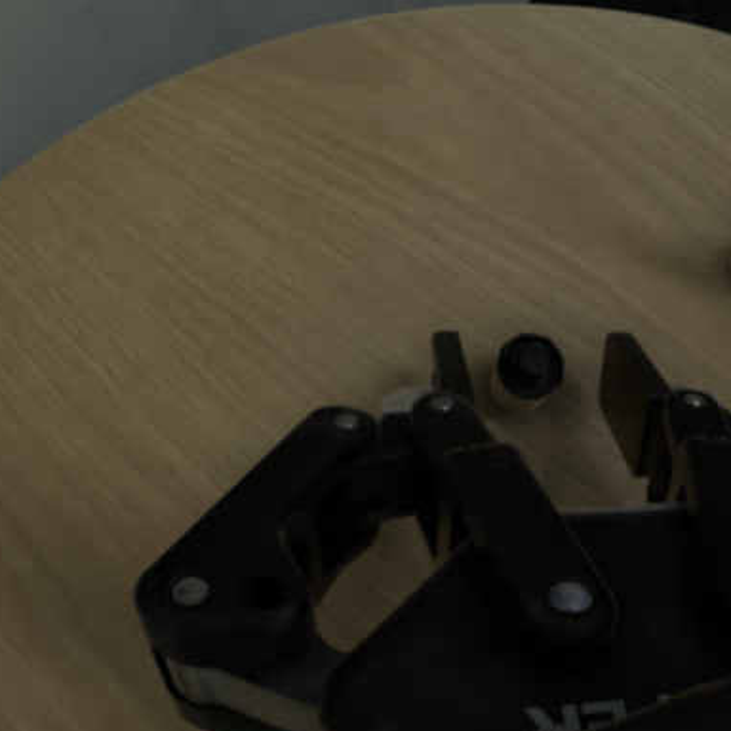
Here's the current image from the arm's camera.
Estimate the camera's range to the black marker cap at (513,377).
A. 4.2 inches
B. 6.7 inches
B
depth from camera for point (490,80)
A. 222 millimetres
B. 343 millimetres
A
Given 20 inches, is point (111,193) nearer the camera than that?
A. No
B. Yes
B
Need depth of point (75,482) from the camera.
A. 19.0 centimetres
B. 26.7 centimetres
A
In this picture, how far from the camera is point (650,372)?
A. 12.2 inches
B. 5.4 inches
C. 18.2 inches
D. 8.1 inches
B
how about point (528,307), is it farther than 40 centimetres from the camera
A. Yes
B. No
B
